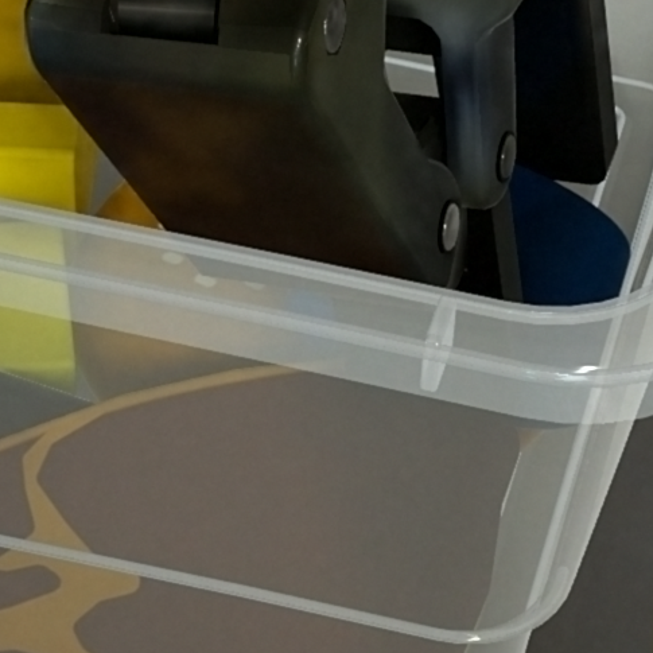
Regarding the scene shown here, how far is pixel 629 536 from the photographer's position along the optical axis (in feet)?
1.187

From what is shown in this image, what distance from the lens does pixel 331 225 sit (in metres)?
0.270

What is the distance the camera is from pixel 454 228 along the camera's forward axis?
0.287 meters

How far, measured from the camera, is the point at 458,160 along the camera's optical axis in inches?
11.75

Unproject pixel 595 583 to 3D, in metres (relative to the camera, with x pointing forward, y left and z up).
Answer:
(0.355, -0.034, -0.033)

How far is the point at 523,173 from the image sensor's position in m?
0.354

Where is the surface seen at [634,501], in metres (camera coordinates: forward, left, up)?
(0.367, -0.041, -0.023)

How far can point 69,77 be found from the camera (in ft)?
0.818

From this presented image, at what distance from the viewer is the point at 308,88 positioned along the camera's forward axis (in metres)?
0.241

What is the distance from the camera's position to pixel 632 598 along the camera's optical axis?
1.158 ft

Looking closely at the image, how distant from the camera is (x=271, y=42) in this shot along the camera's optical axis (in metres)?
0.240

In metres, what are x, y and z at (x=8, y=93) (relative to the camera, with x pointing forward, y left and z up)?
(0.401, 0.046, 0.033)
